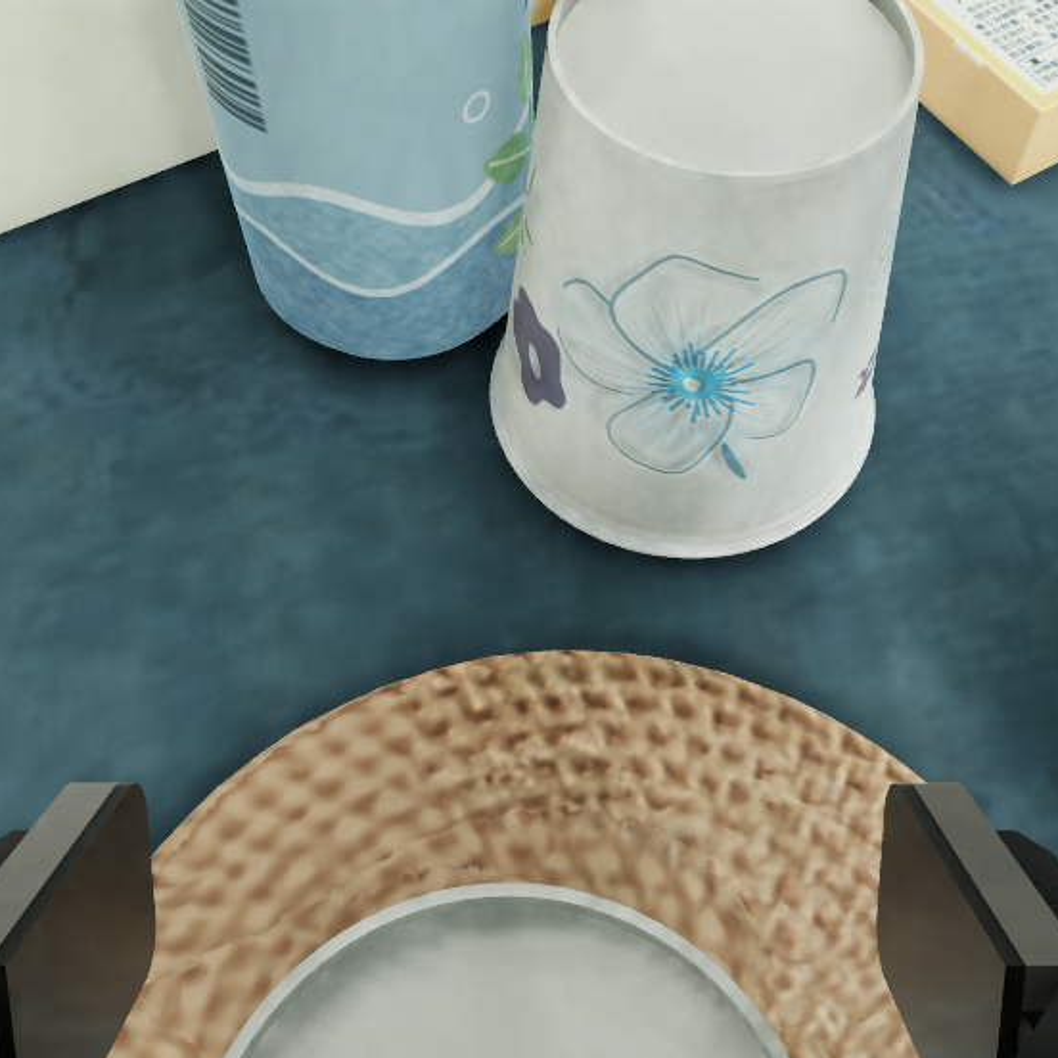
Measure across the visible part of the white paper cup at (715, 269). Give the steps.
Real size ≈ 5.8 cm
Edges: (519, 242), (887, 293)
Size in the image = √((887 - 519)² + (293 - 242)²) = 372 px
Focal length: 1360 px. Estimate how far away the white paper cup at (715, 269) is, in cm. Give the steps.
Distance from the camera = focal length · real size / size in the image = 1360 · 5.8 / 372 = 21.2 cm
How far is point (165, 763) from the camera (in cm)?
22.4
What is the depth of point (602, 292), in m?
0.202
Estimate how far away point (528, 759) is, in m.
0.215
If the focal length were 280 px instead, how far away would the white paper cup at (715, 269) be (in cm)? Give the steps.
Distance from the camera = focal length · real size / size in the image = 280 · 5.8 / 372 = 4.4 cm
